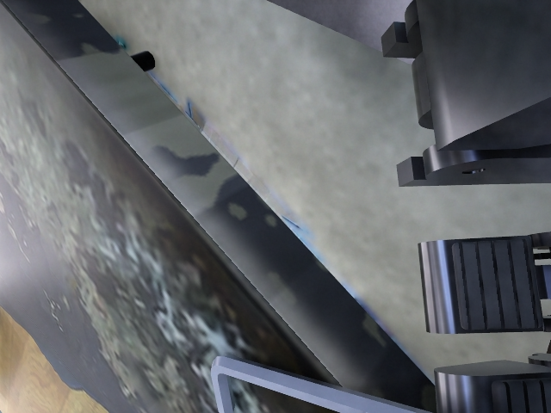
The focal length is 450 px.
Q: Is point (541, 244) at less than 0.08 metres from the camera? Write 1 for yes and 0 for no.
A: 0
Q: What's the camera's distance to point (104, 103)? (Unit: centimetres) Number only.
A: 11.8
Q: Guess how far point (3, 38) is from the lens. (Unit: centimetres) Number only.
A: 13.1
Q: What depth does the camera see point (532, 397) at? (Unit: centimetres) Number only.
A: 8.6
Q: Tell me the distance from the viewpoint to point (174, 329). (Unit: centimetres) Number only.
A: 13.9
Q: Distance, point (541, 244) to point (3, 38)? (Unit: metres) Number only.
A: 0.159
